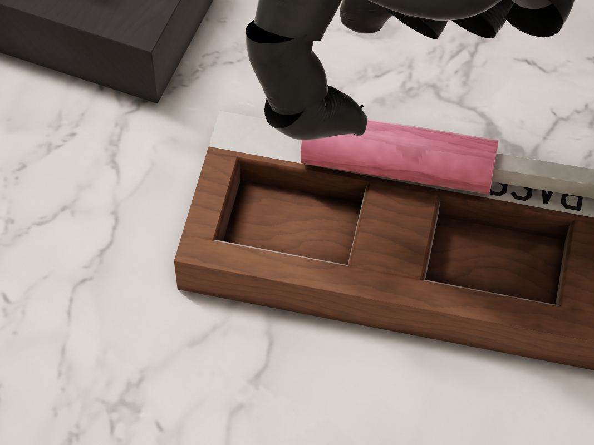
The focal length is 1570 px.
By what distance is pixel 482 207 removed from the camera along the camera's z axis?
57.8 centimetres

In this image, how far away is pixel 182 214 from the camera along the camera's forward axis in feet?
1.966

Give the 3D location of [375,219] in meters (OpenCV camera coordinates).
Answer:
(0.029, -0.001, 0.573)

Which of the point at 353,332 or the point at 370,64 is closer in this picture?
the point at 353,332

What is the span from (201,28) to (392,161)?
122mm

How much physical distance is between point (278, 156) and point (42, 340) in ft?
0.361

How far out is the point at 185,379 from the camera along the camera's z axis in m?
0.563

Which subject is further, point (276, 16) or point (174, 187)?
point (174, 187)

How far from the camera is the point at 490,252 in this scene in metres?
0.581

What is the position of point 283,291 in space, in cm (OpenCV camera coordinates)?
(-0.5, 2.5, 56.5)

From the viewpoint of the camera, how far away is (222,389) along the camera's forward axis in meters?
0.561

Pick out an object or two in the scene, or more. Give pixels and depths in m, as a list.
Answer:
- fork [433,146]: 0.565 m

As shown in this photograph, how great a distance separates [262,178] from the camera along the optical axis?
0.593 m

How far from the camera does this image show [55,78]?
2.076ft

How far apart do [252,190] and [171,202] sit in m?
0.032

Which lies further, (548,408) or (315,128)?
(548,408)

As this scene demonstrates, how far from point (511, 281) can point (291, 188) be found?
0.090 metres

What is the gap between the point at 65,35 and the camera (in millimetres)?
608
